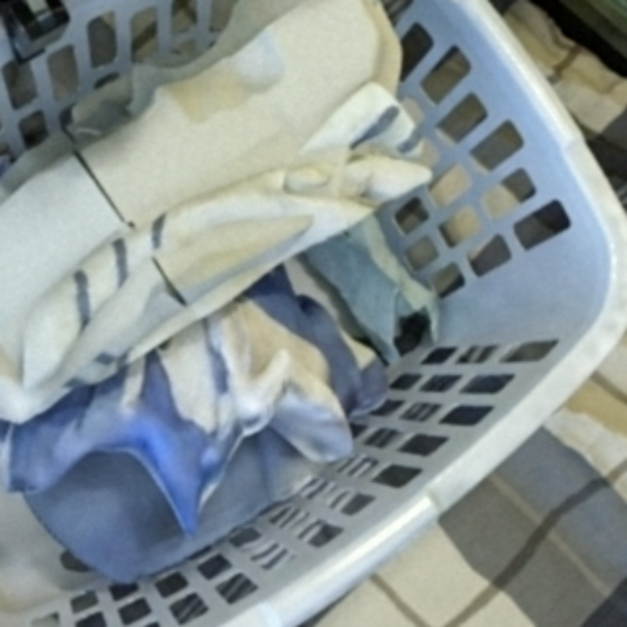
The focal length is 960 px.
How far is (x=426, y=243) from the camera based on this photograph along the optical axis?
0.906m

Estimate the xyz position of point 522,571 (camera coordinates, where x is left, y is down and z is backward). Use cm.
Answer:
(-18.7, 23.4, -89.3)

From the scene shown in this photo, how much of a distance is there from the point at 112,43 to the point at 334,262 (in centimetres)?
28.9

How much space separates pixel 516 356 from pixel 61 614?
0.460 metres

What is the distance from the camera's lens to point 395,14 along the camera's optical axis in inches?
38.09

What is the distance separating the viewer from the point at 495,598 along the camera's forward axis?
88.3 cm

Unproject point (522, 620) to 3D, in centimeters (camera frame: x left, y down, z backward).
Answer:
(-18.5, 27.6, -88.4)

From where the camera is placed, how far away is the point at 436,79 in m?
0.941

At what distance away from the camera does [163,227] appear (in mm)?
570

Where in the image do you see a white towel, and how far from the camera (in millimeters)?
(178,190), 585 millimeters

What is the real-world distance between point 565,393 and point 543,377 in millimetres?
17

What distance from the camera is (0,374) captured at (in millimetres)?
577

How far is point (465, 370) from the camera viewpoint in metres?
0.761

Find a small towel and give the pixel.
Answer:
(393, 288)

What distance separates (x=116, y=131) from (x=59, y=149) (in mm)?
71

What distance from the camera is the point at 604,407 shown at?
2.979ft
